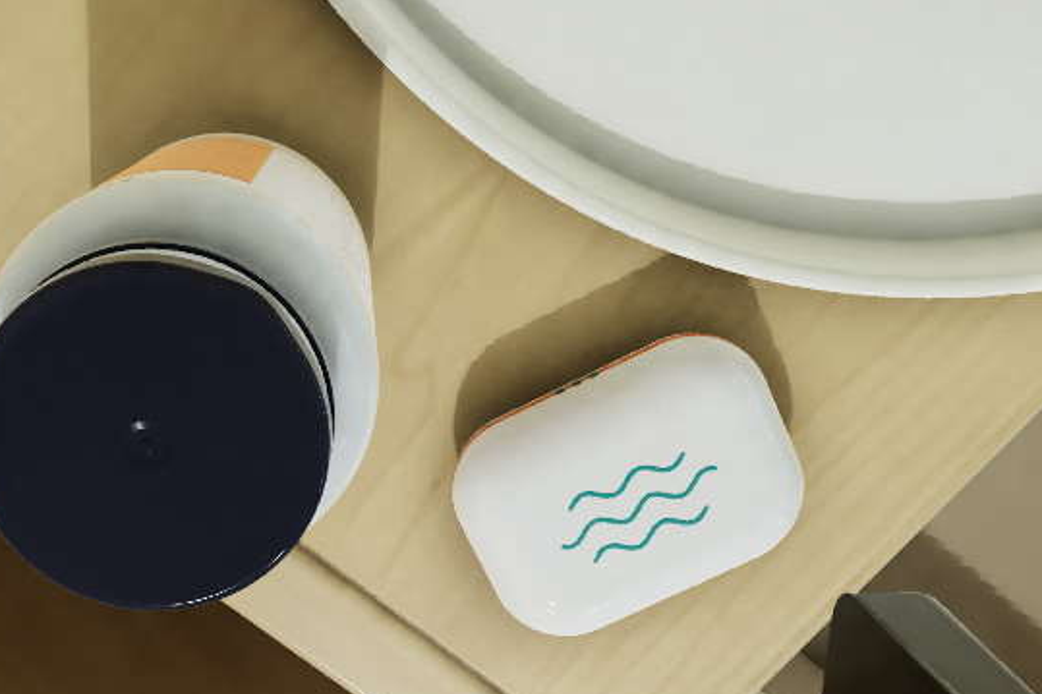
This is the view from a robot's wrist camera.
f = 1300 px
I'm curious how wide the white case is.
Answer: 58 millimeters
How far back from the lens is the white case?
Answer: 225 millimeters
